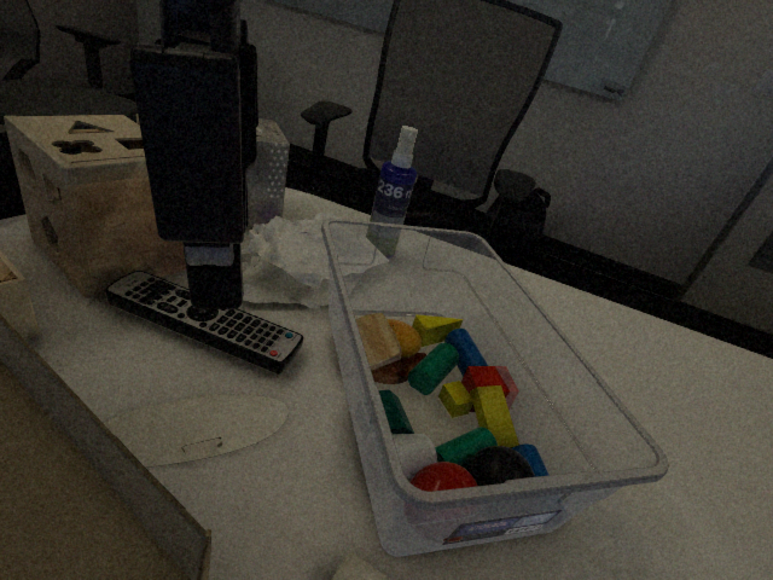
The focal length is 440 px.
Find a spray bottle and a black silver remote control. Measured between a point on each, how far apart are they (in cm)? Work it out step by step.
Spray bottle: at (389, 209), depth ≈ 62.6 cm
Black silver remote control: at (178, 313), depth ≈ 44.3 cm
Difference in the image plane ≈ 25.3 cm
Depth difference = 62.6 − 44.3 = 18.3 cm
Straight-line distance = √(difference in the image plane² + depth difference²) = √(25.3² + 18.3²) = 31.2 cm
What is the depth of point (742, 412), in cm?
56.2
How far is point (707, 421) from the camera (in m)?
0.532
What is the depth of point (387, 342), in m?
0.457
